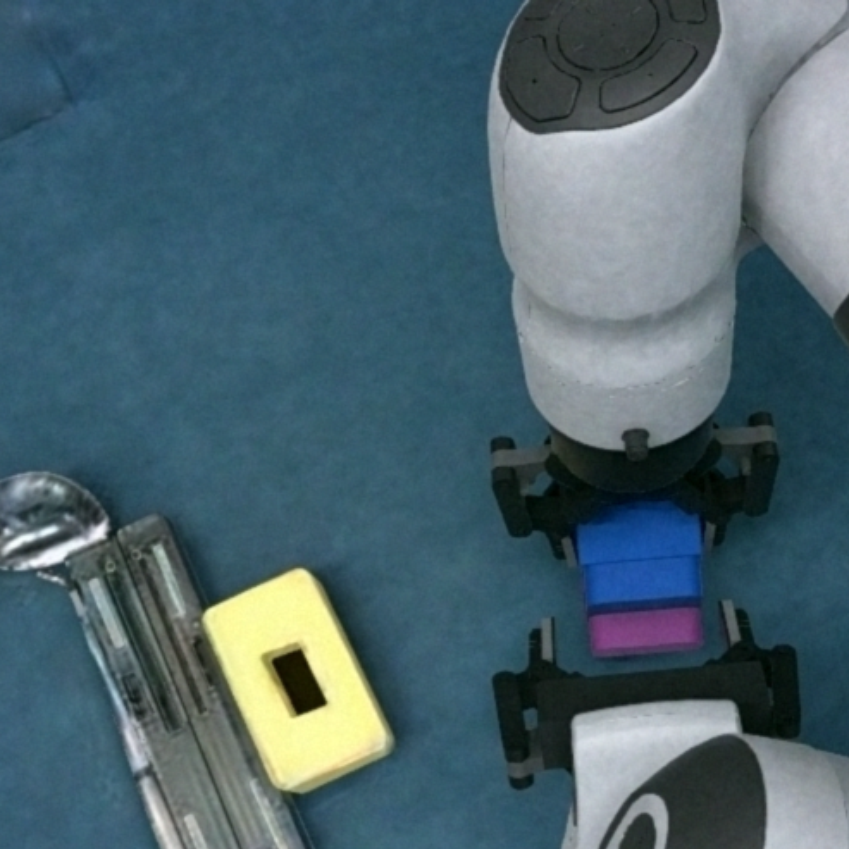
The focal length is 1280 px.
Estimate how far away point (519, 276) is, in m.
0.457
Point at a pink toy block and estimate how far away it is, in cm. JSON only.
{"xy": [663, 638], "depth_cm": 66.6}
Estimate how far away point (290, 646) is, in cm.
70.4
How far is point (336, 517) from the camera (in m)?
0.748
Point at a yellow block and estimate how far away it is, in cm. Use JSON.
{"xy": [259, 639], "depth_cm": 69.7}
